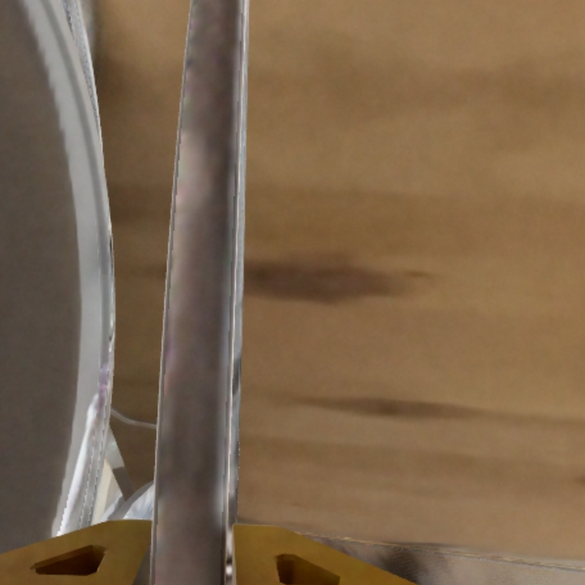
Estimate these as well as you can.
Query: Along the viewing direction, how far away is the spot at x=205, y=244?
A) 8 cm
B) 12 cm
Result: A
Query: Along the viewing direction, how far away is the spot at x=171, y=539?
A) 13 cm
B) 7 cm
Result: B
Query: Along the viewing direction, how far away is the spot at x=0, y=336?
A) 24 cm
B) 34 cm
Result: A
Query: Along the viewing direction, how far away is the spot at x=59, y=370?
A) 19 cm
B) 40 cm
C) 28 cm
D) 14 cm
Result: C
